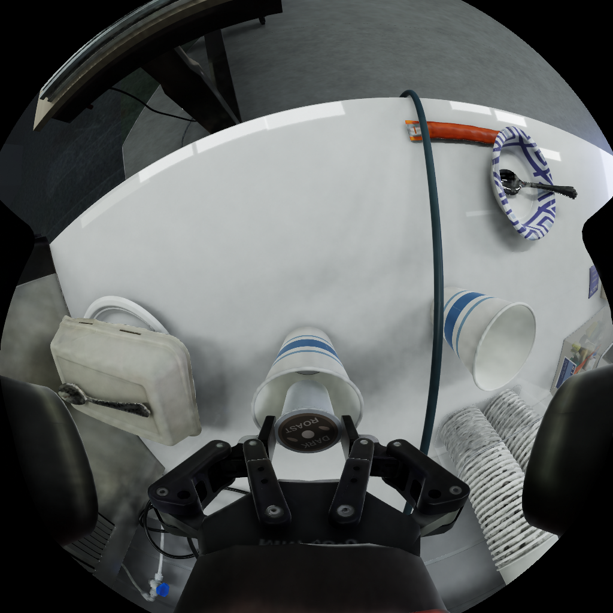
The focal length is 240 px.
(1) How far does the camera sit from the metal spoon at 73,391? Tell me briefly.
Solution: The camera is 19.0 centimeters from the metal spoon at 73,391.
(2) From where this photo was taken, how far away is the orange stick pack at 457,132? Tell me briefly.
Solution: About 18.5 centimeters.
(3) Tell me: the small plastic coffee pod at 309,428 or the patterned paper cup at 501,343, which is nearer the camera? Tell me briefly.
Solution: The small plastic coffee pod is in front.
(4) I need to know if the point at 234,191 is closer than 35 centimeters to the camera. (yes/no)
Solution: Yes.
(5) Camera-to-point at 293,490 range? Tell me briefly.
Solution: It's about 8.1 centimeters away.
(6) What is the true 3D distance from the small plastic coffee pod at 309,428 to the orange stick pack at 457,132? Tell me briefly.
Solution: About 34.1 centimeters apart.
